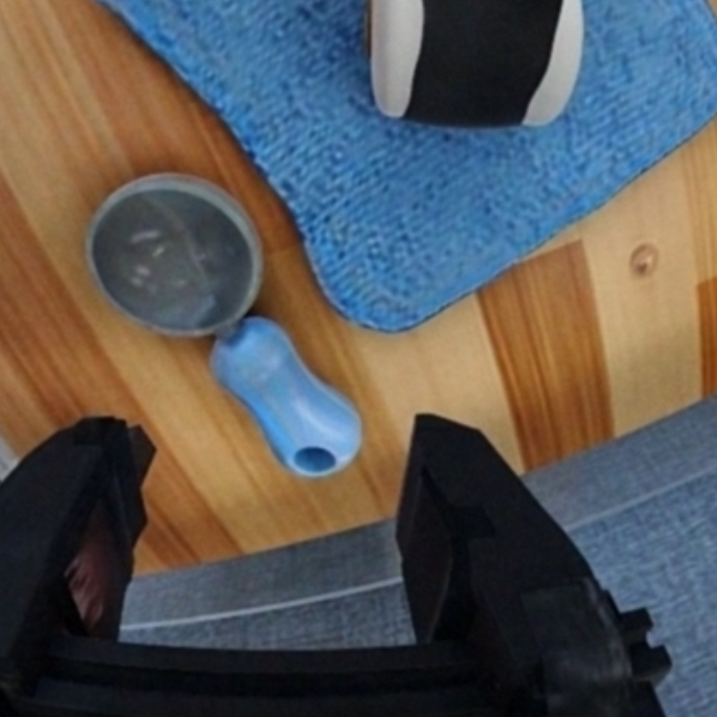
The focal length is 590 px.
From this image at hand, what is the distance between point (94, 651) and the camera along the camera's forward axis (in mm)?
58

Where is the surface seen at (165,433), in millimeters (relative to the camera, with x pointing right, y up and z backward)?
(-53, -22, -155)

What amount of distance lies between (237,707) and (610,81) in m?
0.13

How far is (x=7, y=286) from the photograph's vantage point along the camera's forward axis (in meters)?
0.13

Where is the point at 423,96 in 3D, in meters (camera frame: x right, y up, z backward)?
(0.010, 0.038, -0.081)

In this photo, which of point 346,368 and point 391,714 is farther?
point 346,368

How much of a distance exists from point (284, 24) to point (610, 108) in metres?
0.07

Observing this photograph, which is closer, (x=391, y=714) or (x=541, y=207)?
(x=391, y=714)

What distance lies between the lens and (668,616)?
0.17 metres

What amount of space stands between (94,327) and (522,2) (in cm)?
12.1

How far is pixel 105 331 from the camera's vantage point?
13.8 centimetres

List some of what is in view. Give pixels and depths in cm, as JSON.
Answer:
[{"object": "grey scoop", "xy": [151, 271], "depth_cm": 12.4}]

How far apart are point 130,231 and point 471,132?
0.248ft

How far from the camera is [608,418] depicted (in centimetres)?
16.3

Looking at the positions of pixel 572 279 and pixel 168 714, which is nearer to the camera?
pixel 168 714

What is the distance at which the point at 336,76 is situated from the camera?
0.343 feet

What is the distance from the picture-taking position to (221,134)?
4.54 inches

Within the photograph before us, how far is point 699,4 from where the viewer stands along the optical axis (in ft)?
0.32
